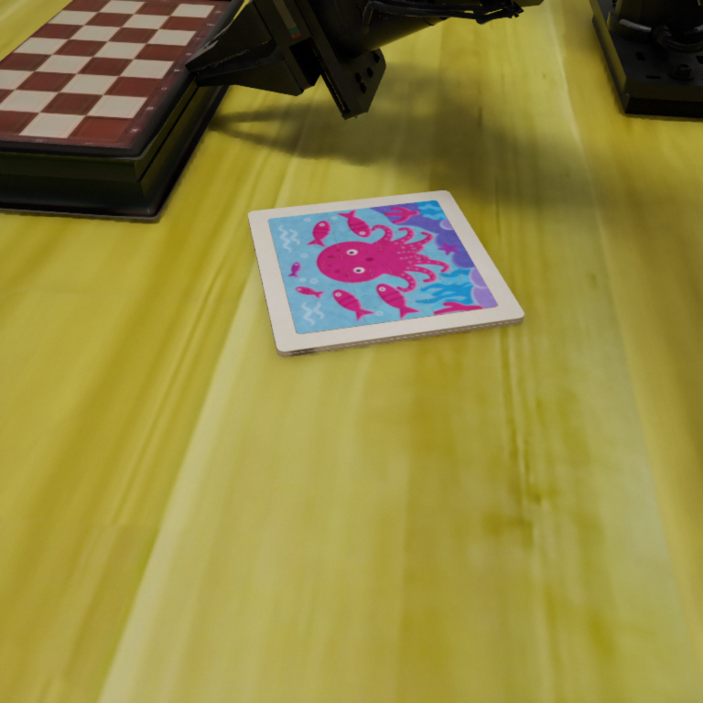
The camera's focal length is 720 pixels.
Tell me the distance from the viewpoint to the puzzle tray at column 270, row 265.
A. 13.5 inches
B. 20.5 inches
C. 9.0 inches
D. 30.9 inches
A
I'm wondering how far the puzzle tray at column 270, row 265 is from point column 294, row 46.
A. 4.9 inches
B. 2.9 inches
A
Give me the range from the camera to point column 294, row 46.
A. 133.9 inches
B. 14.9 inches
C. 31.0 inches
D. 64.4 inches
B
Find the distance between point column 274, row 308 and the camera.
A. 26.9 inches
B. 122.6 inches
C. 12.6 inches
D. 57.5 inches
C
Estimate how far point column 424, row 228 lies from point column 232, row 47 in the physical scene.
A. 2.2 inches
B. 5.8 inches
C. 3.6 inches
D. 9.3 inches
B
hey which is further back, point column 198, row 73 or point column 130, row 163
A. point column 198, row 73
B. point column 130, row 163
A
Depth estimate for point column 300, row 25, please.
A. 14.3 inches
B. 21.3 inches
A
